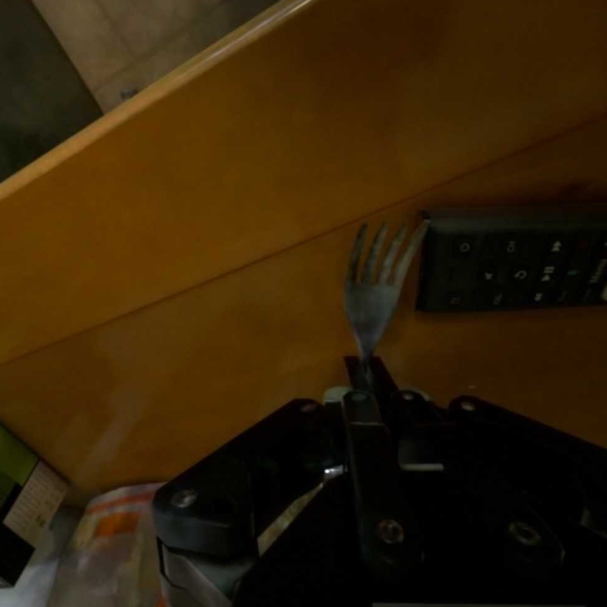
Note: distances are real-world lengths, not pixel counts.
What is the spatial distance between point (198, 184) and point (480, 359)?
0.191 m

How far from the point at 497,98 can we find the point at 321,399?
194mm

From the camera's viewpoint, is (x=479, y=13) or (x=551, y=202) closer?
(x=479, y=13)

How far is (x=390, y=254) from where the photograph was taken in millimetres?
121

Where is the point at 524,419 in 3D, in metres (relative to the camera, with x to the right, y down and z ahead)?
(0.068, 0.036, 0.109)

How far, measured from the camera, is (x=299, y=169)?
0.513 ft

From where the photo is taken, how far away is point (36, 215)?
175 millimetres

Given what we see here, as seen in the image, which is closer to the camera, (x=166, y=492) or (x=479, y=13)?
(x=166, y=492)

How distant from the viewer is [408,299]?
194 mm

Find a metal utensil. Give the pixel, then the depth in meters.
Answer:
[362,308], 0.145 meters

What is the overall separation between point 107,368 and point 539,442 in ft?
0.801

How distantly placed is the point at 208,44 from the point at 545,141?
965 mm

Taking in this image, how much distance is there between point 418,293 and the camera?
166 millimetres

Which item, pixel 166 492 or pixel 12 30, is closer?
pixel 166 492

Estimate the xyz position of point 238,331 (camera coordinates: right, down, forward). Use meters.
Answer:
(-0.040, 0.017, 0.214)

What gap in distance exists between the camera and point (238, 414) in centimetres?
26.1

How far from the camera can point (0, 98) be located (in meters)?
0.934

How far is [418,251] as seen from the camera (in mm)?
160
